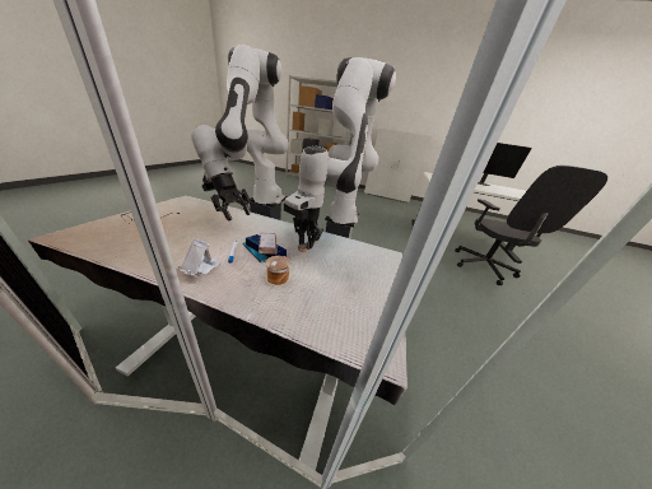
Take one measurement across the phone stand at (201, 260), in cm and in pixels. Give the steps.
Real size ≈ 9.3 cm
Edge pixels: (192, 276), (208, 249)
Size in pixels = sqrt((208 - 192)^2 + (276 - 249)^2) = 31 px
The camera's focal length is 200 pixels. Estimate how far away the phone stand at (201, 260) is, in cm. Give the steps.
Depth = focal length * real size / size in pixels = 200 * 9.3 / 31 = 60.0 cm
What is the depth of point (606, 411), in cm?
111.5
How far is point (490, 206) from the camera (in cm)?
187.4
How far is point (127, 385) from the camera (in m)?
0.935
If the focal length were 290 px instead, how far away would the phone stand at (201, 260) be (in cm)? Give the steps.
Depth = focal length * real size / size in pixels = 290 * 9.3 / 31 = 87.0 cm
